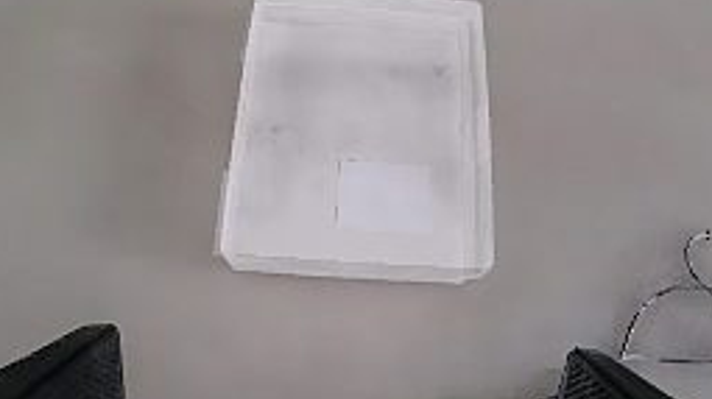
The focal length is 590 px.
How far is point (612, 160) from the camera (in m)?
0.230
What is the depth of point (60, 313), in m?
0.200
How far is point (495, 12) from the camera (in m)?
0.253
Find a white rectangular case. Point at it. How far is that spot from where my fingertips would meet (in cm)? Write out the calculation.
Where the fingertips would meet: pixel (341, 383), depth ≈ 11.8 cm
White rectangular case: pixel (344, 107), depth ≈ 20.2 cm
Ahead = object depth − fingertip depth = 20.2 − 11.8 = 8.4 cm
Right of the fingertips ≈ 0.1 cm
Down from the fingertips ≈ -6.8 cm
Total distance = √(ahead² + right² + down²) = √(8.4² + 0.1² + (-6.8)²) = 10.8 cm
